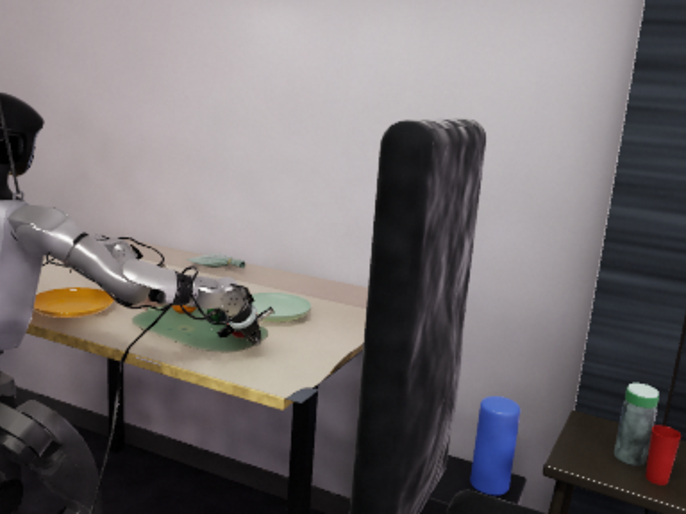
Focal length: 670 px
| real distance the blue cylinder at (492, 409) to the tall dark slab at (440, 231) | 0.8 meters. |
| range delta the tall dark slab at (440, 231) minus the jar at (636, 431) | -0.3 meters. |
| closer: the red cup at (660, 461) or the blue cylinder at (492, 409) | The red cup. |
